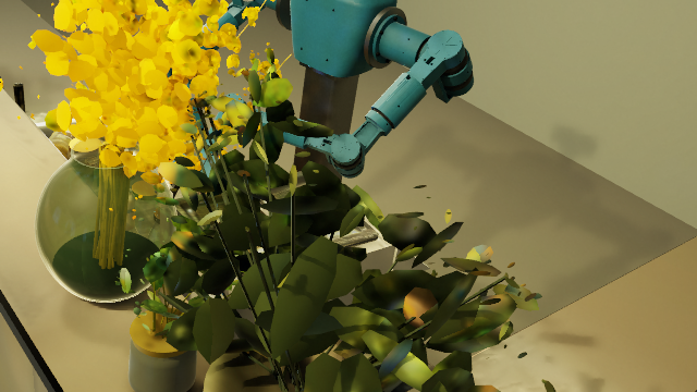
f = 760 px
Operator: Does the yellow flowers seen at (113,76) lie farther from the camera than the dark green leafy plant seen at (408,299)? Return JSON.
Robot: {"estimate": true}
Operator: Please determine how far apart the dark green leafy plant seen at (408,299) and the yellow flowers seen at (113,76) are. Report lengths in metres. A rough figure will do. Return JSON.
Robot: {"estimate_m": 0.55}
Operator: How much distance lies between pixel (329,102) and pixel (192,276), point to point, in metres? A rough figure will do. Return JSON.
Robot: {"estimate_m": 1.31}
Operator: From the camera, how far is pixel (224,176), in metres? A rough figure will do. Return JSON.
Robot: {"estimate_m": 1.05}
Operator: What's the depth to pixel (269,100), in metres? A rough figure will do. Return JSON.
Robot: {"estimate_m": 0.88}
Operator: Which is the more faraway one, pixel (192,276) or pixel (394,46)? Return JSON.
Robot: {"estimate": "pixel (394,46)"}
